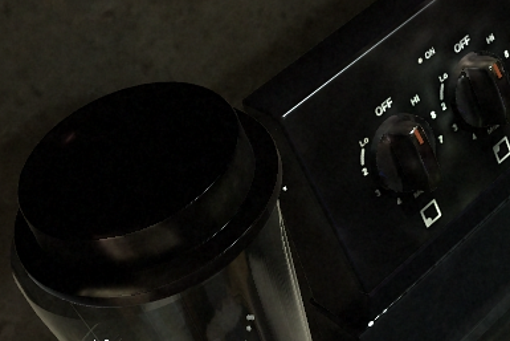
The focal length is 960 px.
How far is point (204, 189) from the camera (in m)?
0.46
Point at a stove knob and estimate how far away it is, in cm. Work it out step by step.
Position in the image: (478, 86)
Endpoints: (469, 53), (488, 124)
Size in pixels = √((488 − 469)² + (124 − 53)²) = 73 px
Actual size ≈ 4.9 cm
Distance from the camera = focal length × actual size ÷ size in pixels = 960 × 4.9 ÷ 73 = 64.4 cm
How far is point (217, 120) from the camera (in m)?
0.49
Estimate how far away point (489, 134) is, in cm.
65.1
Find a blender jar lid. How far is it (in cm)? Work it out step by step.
Position in the image: (151, 182)
Endpoints: (17, 256), (267, 131)
Size in pixels = √((267 − 17)² + (256 − 131)²) = 280 px
Actual size ≈ 14.6 cm
Distance from the camera = focal length × actual size ÷ size in pixels = 960 × 14.6 ÷ 280 = 50.1 cm
